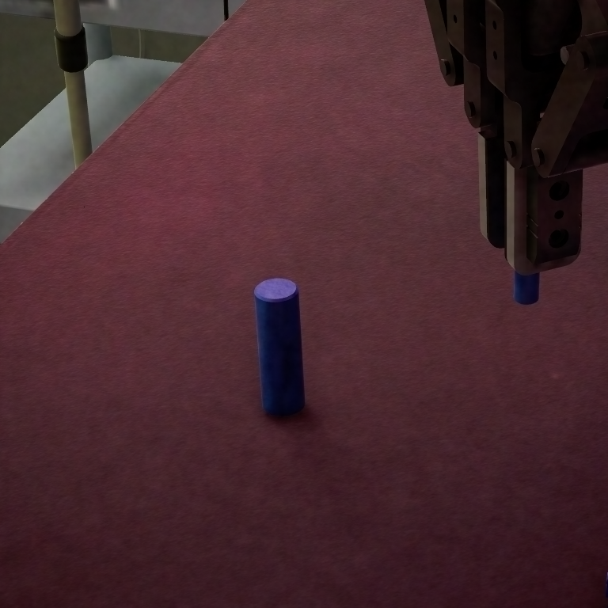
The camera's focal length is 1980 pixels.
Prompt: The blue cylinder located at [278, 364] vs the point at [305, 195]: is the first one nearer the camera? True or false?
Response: True

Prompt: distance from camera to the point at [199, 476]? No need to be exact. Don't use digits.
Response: Twenty-seven inches

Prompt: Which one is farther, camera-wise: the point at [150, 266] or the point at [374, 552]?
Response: The point at [150, 266]

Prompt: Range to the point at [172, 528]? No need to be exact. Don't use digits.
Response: Twenty-six inches

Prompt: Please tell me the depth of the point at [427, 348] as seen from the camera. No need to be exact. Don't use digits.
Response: Twenty-nine inches

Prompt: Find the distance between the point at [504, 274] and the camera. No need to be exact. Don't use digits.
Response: Thirty-one inches

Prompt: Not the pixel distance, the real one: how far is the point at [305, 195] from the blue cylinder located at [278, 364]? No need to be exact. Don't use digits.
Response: Seven inches

